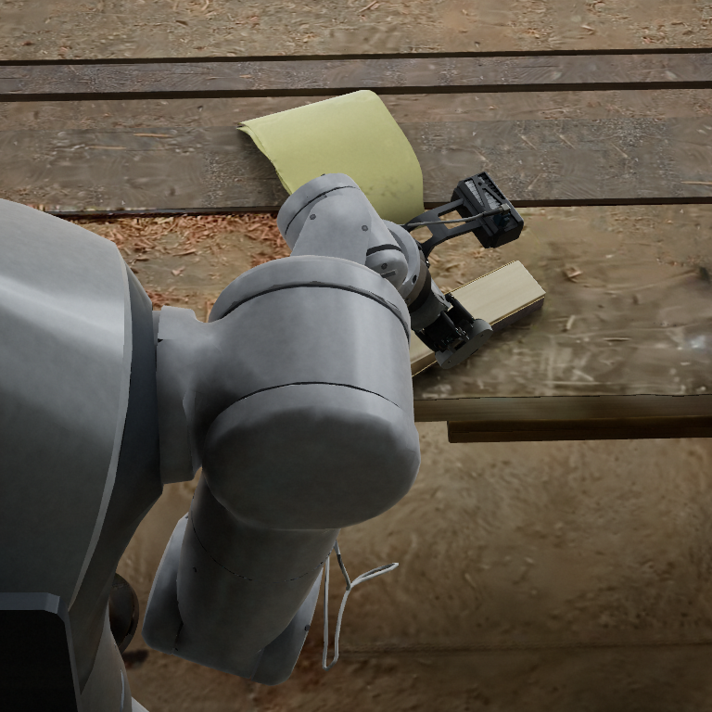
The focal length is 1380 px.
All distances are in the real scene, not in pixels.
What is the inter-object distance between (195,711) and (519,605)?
491mm

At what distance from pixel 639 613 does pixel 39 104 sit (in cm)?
111.1

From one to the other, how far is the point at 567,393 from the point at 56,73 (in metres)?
0.699

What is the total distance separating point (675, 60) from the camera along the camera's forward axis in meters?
1.599

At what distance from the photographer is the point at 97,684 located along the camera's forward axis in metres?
0.912

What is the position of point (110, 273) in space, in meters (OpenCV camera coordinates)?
(-0.123, -0.042, 0.690)

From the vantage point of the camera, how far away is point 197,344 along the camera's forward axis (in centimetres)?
71.8

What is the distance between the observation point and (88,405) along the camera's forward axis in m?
0.642

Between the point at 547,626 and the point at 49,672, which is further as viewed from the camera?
the point at 547,626

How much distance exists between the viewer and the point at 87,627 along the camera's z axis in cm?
79.2

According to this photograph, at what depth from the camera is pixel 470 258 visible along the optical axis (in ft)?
4.725

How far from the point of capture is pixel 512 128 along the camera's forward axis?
153.8cm

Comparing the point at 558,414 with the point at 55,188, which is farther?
the point at 55,188

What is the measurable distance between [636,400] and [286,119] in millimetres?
488

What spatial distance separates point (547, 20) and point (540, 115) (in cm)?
14.7

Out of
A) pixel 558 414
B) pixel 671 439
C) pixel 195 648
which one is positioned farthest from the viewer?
pixel 671 439

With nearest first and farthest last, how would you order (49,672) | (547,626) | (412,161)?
(49,672), (412,161), (547,626)

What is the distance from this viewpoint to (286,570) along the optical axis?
825 millimetres

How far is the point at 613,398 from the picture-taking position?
1.352 m

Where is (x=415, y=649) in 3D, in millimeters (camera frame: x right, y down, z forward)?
(86, 422, 1983)

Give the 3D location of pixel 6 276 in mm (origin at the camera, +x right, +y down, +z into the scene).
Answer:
(-161, -37, 636)

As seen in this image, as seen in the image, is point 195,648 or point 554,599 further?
point 554,599

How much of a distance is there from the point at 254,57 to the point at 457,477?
2.647ft
